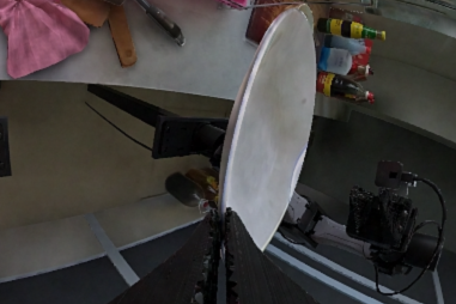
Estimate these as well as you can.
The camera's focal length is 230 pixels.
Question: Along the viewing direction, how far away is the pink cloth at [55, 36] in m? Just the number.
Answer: 0.199

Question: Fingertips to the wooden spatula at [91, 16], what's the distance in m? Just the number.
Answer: 0.292

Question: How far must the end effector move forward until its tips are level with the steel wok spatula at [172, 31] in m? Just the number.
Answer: 0.291

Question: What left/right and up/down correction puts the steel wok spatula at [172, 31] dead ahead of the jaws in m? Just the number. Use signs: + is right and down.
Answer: (-0.085, -0.099)

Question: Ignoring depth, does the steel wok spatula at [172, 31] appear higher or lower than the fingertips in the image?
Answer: higher

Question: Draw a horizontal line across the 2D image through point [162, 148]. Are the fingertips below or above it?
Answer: below

